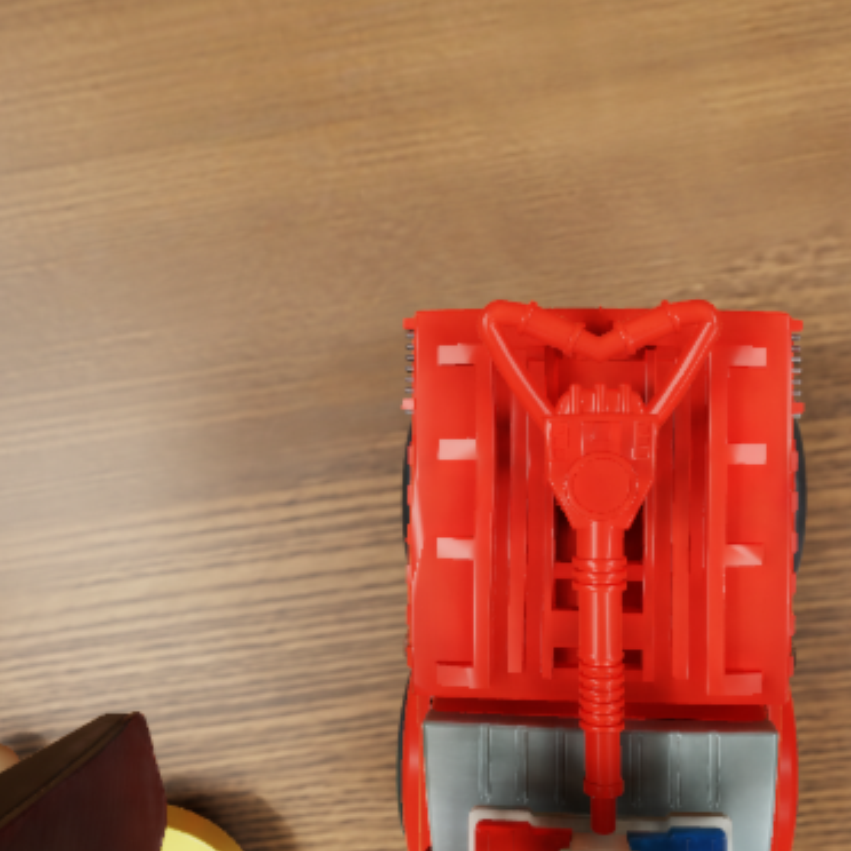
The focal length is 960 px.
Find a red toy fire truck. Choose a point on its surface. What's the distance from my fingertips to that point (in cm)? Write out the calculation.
Where the fingertips would meet: at (588, 768), depth ≈ 9.6 cm
Red toy fire truck: at (552, 753), depth ≈ 10.9 cm
Forward = object depth - fingertip depth = 10.9 - 9.6 = 1.3 cm
Right of the fingertips ≈ -0.4 cm
Down from the fingertips ≈ 0.3 cm
Total distance = √(forward² + right² + down²) = √(1.3² + (-0.4)² + 0.3²) = 1.4 cm
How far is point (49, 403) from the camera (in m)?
0.18
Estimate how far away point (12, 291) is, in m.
0.18
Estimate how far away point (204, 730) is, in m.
0.18
